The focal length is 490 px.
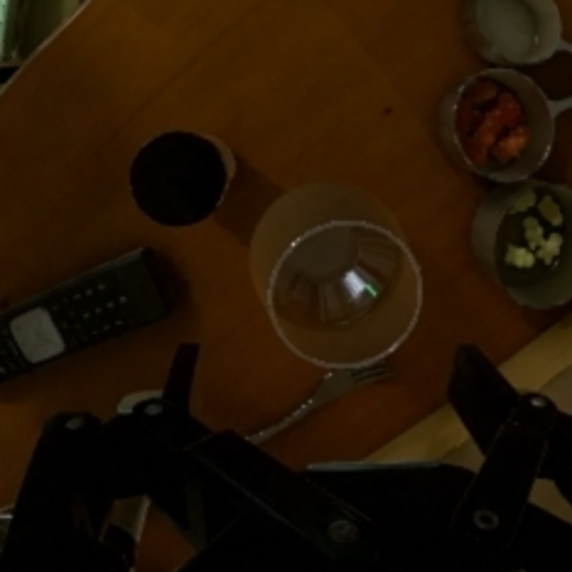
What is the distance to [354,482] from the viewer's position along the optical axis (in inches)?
3.59

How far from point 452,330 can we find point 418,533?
286 millimetres

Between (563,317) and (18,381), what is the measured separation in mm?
432

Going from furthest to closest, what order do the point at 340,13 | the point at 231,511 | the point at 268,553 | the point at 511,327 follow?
1. the point at 511,327
2. the point at 340,13
3. the point at 231,511
4. the point at 268,553

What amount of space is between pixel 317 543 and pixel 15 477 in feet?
1.360

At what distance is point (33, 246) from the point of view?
31.3 cm

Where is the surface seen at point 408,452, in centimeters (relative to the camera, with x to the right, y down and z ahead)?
(9.4, 12.4, 34.7)

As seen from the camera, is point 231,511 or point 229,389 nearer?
point 231,511

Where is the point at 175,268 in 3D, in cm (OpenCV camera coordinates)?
(-7.4, -1.2, 32.4)

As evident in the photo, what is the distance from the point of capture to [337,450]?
14.70 inches

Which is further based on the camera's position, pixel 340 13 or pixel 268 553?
pixel 340 13

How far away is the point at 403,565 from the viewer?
0.070 metres

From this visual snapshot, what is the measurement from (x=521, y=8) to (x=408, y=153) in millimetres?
137

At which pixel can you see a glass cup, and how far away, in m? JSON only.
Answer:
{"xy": [337, 290], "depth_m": 0.319}

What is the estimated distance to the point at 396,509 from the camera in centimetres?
8.3

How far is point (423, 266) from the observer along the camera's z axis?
1.082 feet

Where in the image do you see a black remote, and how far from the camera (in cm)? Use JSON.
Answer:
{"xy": [89, 320], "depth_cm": 30.3}

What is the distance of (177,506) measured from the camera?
108mm

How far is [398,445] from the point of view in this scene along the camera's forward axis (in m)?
0.360

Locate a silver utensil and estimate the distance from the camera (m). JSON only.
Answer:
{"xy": [330, 381], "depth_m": 0.351}
